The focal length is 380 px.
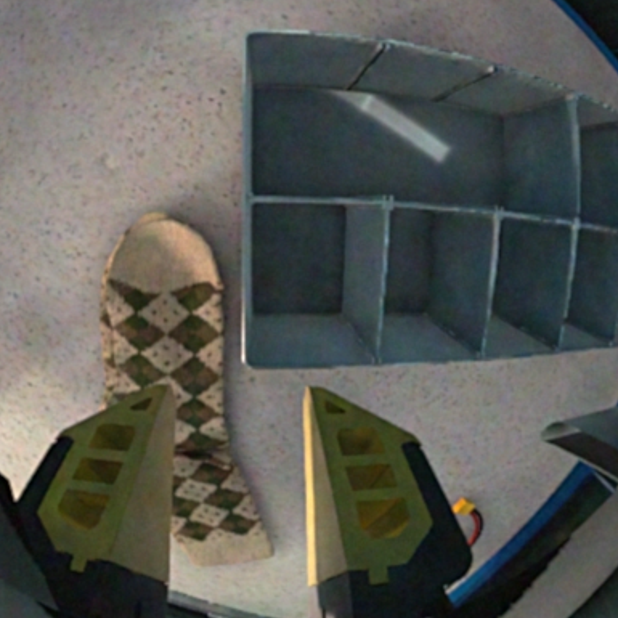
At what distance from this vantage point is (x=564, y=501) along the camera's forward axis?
38.9 centimetres

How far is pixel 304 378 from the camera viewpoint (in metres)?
0.264

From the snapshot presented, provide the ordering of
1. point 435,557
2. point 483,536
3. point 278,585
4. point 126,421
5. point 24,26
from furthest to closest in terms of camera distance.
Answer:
point 483,536
point 278,585
point 24,26
point 126,421
point 435,557

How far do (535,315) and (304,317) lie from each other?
155 millimetres

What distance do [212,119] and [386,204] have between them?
0.127 metres

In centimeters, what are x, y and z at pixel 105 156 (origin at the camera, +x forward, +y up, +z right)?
(20.4, 9.9, -12.9)

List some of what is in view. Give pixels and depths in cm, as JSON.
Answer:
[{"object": "grey compartment box", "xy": [341, 207], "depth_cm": 23.2}, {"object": "argyle sock", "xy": [162, 276], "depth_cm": 21.8}]

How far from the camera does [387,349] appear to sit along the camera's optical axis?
198 millimetres

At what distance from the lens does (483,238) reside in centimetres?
18.3

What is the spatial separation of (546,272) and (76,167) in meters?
0.311

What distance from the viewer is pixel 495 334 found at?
22.4cm

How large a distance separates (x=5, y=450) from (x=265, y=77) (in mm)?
377

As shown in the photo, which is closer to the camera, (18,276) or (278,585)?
(18,276)

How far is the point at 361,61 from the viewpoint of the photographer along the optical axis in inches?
6.47

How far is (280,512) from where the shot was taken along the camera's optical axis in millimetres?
299

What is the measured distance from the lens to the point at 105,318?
0.228m

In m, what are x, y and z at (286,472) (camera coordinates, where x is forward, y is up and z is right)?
(0.286, -0.133, -0.015)

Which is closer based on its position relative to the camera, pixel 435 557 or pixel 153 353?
pixel 435 557
